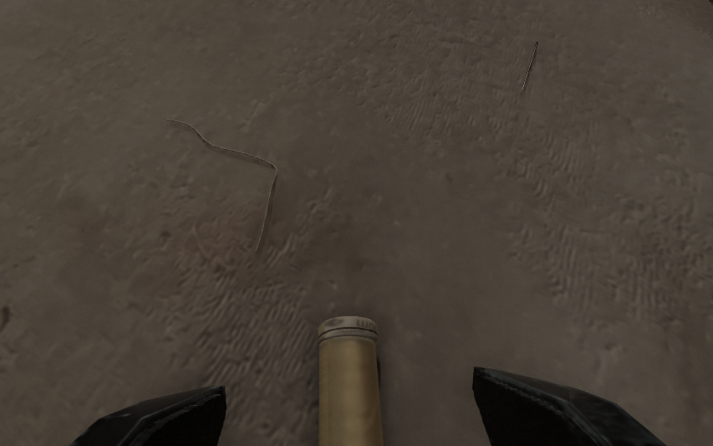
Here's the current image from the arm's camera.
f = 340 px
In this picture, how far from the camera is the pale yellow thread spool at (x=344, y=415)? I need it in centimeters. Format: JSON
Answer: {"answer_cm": 8}
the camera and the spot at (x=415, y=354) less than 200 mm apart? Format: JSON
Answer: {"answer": true}
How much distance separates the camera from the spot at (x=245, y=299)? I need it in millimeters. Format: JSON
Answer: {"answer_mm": 116}
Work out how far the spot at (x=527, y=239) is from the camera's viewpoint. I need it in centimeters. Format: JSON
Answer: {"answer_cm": 13}
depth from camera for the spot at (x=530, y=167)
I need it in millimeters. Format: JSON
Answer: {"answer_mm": 143}
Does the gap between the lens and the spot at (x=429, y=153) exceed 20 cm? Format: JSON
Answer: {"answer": false}
